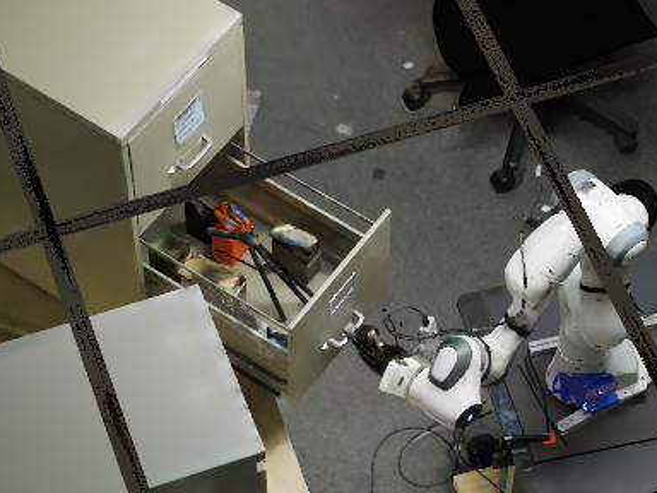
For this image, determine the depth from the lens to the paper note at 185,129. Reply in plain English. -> 4.33 m.
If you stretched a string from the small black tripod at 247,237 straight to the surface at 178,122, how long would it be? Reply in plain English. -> Around 0.33 m, point to point.
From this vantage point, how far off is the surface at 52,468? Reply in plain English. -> About 3.83 m.
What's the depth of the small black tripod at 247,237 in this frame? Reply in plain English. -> Close to 4.50 m.
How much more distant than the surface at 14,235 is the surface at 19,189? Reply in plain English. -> That's about 1.92 m.
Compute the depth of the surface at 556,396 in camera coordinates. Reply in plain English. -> 4.84 m, roughly.
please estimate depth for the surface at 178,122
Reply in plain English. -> 4.30 m, roughly.
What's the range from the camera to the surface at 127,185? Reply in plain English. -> The camera is 4.25 m from the surface at 127,185.
